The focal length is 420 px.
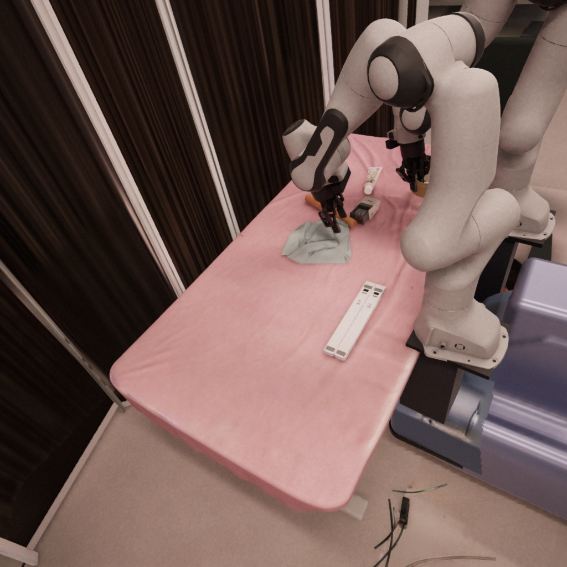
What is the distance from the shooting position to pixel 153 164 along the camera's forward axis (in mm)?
1418

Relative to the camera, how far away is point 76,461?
5.590 feet

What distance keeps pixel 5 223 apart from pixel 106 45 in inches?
22.83

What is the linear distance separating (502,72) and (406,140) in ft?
3.390

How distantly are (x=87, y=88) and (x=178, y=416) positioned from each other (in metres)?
0.853

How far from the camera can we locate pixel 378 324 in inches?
45.04

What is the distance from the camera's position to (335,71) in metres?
1.950

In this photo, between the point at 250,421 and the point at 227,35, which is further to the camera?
the point at 227,35

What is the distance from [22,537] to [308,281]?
136.8 centimetres

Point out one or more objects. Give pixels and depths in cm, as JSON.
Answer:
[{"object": "long flat white slab", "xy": [368, 294], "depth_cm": 120.4}, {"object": "cloth", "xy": [313, 236], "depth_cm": 139.5}]

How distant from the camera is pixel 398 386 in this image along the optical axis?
1.014 m

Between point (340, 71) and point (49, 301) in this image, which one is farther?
point (340, 71)

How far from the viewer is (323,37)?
1.823 meters

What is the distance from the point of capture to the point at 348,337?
111.3cm

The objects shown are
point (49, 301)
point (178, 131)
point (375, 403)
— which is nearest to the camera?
point (375, 403)

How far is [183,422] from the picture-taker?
40.85 inches

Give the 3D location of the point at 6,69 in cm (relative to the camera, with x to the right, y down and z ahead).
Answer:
(-64.1, -49.5, 98.3)

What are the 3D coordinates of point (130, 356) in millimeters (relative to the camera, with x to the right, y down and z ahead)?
(-433, 208, 1206)
